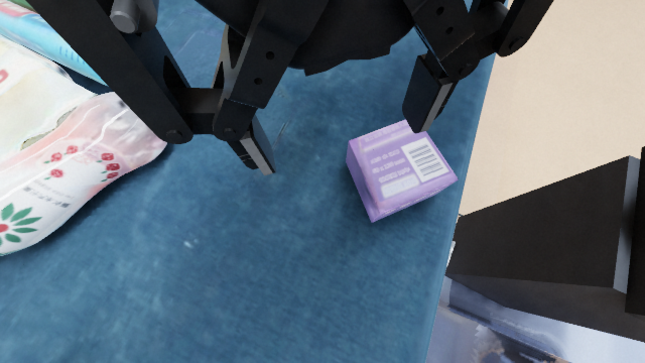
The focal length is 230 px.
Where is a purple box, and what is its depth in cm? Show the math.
Pixel: (388, 185)
Edges: (354, 184), (437, 148)
Apparent span = √((437 − 354)² + (184 − 148)²) = 90 px
Physical span ≈ 7.7 cm
Distance = focal length × physical span / apparent span = 230 × 7.7 / 90 = 19.7 cm
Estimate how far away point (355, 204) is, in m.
0.223
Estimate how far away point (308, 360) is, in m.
0.182
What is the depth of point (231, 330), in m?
0.191
